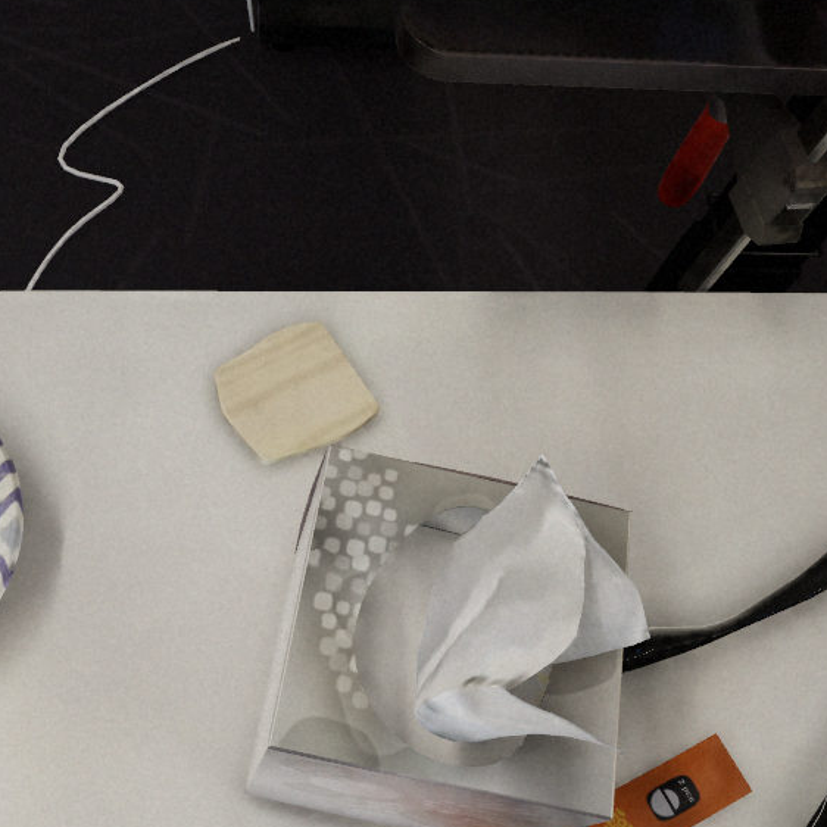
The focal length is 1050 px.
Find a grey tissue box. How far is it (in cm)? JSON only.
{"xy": [520, 596], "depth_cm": 31.4}
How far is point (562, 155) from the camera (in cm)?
159.6
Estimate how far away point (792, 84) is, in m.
0.466
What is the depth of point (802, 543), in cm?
52.5
